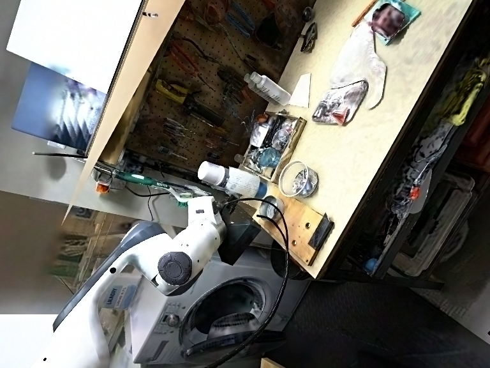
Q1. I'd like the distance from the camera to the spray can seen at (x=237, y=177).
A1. 85.8 cm

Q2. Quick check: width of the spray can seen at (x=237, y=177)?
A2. 8.0 cm

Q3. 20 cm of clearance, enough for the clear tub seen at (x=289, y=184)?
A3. yep

